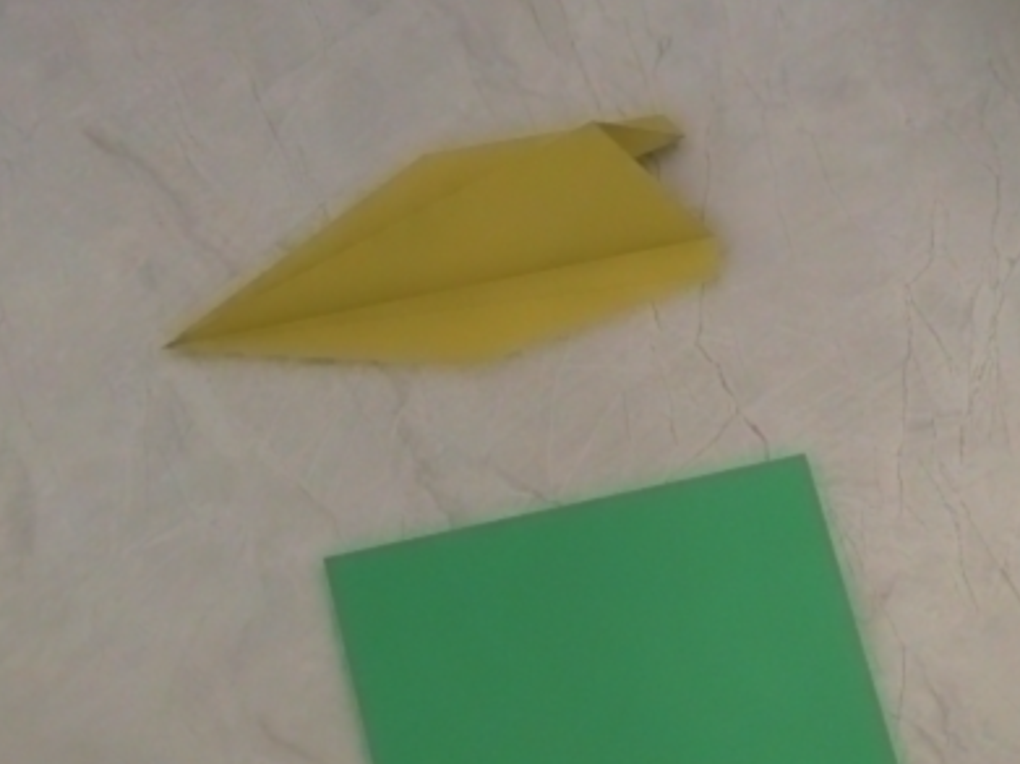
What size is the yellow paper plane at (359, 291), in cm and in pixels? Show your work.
Real span ≈ 19.2 cm
Edge pixels: (197, 351), (659, 183)
Span in the image = sqrt((659 - 197)^2 + (351 - 183)^2) = 492 px
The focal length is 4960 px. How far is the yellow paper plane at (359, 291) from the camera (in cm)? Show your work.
Distance = focal length * real span / span in the image = 4960 * 19.2 / 492 = 193.6 cm
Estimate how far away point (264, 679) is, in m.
1.872
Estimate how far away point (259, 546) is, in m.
1.900
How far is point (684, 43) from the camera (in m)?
2.015
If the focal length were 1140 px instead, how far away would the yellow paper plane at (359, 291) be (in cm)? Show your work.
Distance = focal length * real span / span in the image = 1140 * 19.2 / 492 = 44.5 cm
